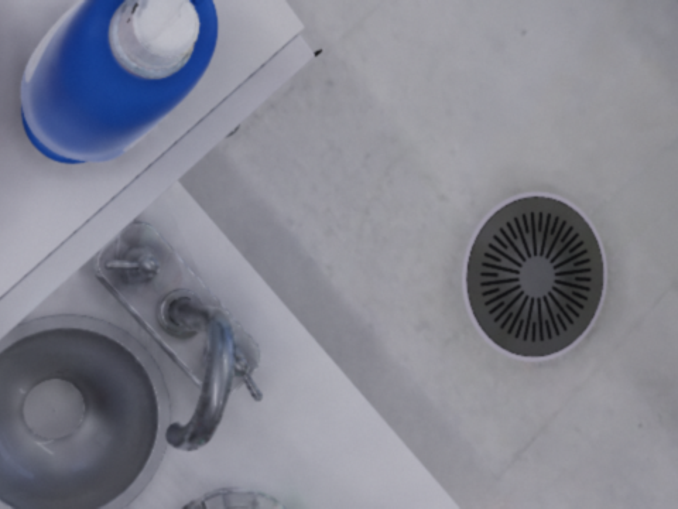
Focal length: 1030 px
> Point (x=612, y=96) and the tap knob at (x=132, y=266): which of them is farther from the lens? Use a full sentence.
Of point (x=612, y=96) and the tap knob at (x=132, y=266), the camera is farther from point (x=612, y=96).
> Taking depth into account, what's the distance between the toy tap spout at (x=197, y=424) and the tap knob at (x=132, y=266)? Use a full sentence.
The distance separating the toy tap spout at (x=197, y=424) and the tap knob at (x=132, y=266) is roughly 0.4 ft.
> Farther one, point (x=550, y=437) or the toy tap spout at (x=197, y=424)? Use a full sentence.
Seen from the camera, of point (x=550, y=437) and the toy tap spout at (x=197, y=424) the further one is point (x=550, y=437).
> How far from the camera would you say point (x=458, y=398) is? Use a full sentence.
The distance from the camera to point (x=458, y=398) is 4.6 ft.
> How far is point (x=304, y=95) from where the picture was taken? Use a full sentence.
Point (x=304, y=95) has a depth from the camera of 4.3 ft.
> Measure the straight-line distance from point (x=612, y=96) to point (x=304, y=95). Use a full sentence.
The 3D distance between point (x=612, y=96) and point (x=304, y=95) comes to 1.6 ft.
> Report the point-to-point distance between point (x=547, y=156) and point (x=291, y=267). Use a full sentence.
distance from point (x=547, y=156) to point (x=291, y=267) is roughly 1.3 ft
